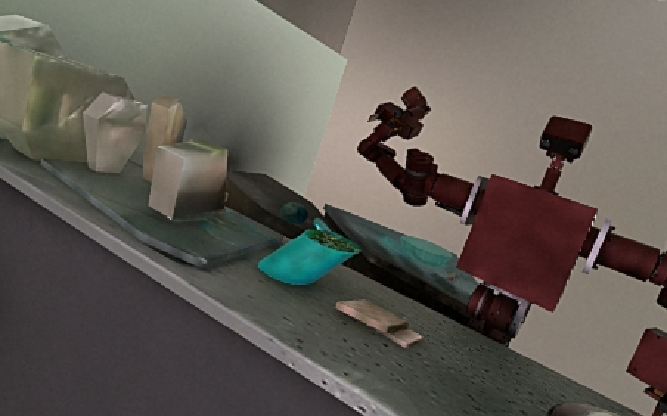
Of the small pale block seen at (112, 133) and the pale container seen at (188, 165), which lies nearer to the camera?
The pale container.
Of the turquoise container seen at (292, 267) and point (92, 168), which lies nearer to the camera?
The turquoise container seen at (292, 267).
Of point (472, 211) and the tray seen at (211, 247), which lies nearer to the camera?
The tray seen at (211, 247).
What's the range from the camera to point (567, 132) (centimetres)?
111.6 centimetres.
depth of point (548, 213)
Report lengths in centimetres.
115.0 centimetres.
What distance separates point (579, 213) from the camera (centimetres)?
110.9 centimetres.
